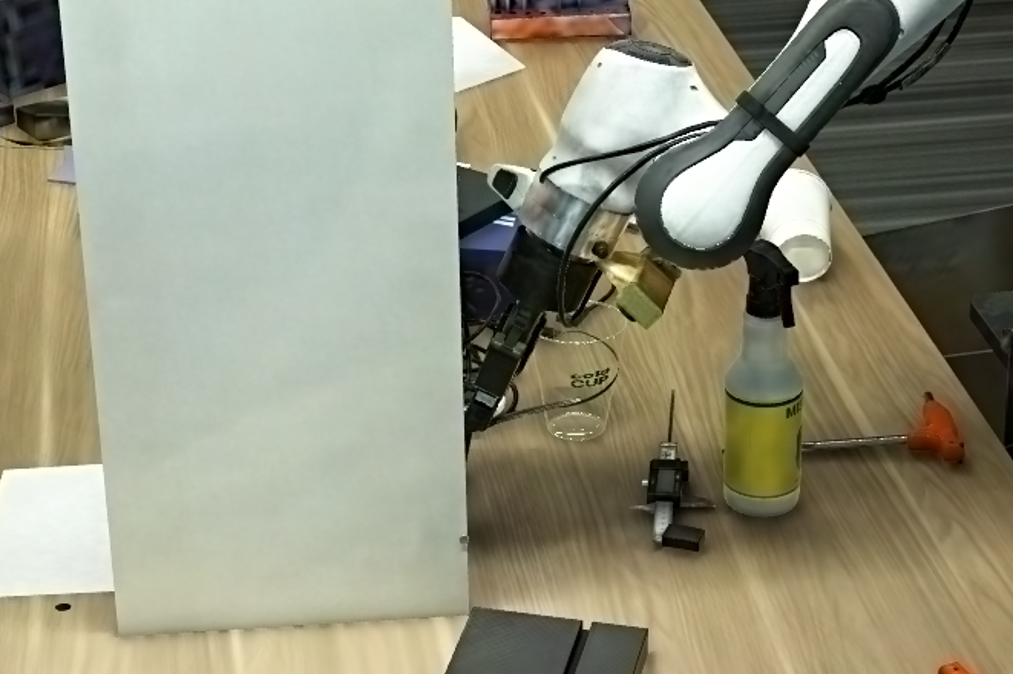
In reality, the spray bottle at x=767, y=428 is seven centimetres wide.
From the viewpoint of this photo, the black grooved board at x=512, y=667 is two hundred six centimetres away.
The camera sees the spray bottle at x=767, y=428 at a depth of two hundred twenty-six centimetres.
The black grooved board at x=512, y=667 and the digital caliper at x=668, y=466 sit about thirty-seven centimetres from each other.
